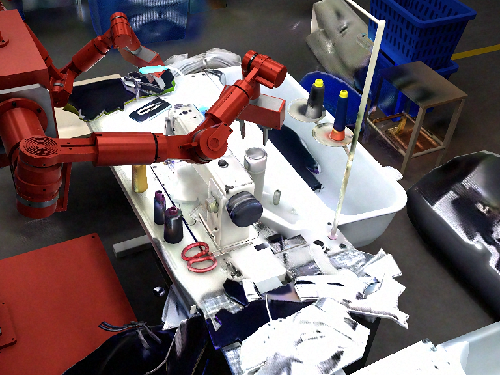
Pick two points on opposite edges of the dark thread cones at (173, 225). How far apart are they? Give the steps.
Real span ~ 5.0 cm
Endpoints: (164, 225), (182, 225)
Span in the image = 182 - 164 = 18 px
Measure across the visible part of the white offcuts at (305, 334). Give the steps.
Real span ~ 27.9 cm
Endpoints: (252, 334), (369, 334)
Span in the image = 369 - 252 = 117 px
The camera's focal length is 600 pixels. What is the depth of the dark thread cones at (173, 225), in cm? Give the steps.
Distance from the camera = focal length * real span / span in the image = 600 * 5.0 / 18 = 166.7 cm
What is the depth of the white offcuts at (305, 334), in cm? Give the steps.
Distance from the camera = focal length * real span / span in the image = 600 * 27.9 / 117 = 143.1 cm
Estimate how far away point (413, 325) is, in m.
2.33
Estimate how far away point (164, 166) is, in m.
1.88
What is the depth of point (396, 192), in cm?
193.5
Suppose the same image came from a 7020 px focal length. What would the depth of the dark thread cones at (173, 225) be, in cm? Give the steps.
Distance from the camera = focal length * real span / span in the image = 7020 * 5.0 / 18 = 1950.0 cm
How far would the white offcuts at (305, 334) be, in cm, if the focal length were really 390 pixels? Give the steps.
Distance from the camera = focal length * real span / span in the image = 390 * 27.9 / 117 = 93.0 cm
